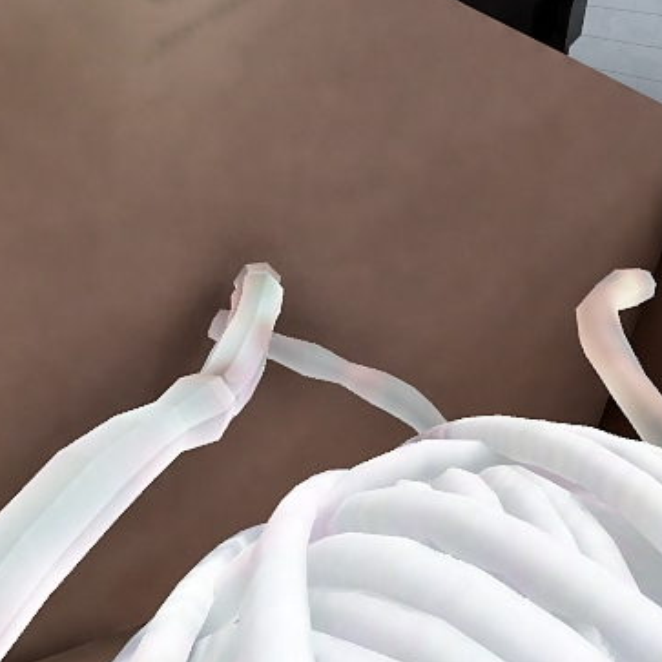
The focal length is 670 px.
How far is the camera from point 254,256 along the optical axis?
9.9cm

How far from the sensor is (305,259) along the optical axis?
104 millimetres

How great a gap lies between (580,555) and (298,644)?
0.015 metres

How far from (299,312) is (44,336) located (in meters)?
0.035

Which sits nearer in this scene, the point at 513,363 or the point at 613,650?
the point at 613,650

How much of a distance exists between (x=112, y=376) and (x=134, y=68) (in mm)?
40

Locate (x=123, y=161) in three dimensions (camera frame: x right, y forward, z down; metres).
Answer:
(-0.024, 0.082, -0.021)

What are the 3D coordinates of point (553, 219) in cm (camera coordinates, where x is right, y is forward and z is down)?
(4.7, 13.7, -2.3)

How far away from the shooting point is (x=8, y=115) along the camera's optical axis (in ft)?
0.242

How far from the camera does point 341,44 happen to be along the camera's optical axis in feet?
0.295

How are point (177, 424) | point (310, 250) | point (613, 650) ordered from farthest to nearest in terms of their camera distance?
point (310, 250)
point (177, 424)
point (613, 650)

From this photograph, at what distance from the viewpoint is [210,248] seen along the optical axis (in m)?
0.094

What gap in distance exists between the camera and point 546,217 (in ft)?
0.444

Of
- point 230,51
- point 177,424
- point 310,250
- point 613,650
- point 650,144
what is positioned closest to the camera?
point 613,650

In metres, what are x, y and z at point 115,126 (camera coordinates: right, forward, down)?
(-0.024, 0.080, -0.024)

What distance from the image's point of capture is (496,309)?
139mm

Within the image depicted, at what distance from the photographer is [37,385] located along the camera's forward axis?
91 millimetres

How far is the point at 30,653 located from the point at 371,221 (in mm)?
74

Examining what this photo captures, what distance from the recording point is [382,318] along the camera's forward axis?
4.72 inches

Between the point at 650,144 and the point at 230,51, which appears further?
the point at 650,144

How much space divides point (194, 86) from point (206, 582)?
5.6 centimetres

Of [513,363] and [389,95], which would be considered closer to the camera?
[389,95]

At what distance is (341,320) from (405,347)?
0.018 m
